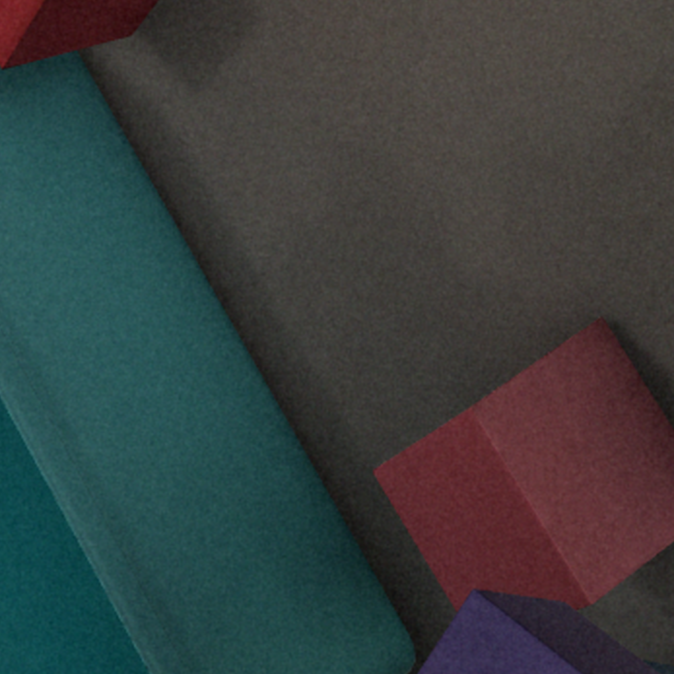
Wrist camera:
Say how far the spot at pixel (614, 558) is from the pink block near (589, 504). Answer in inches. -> 0.6
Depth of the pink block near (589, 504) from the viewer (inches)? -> 14.9
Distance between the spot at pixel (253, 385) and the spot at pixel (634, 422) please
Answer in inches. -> 7.9
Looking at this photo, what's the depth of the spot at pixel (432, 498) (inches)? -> 15.8
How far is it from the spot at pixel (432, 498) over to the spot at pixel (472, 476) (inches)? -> 0.9
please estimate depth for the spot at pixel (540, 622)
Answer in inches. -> 9.0
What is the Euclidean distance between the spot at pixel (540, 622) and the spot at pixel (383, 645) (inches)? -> 12.7
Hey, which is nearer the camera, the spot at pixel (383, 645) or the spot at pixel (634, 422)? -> spot at pixel (634, 422)
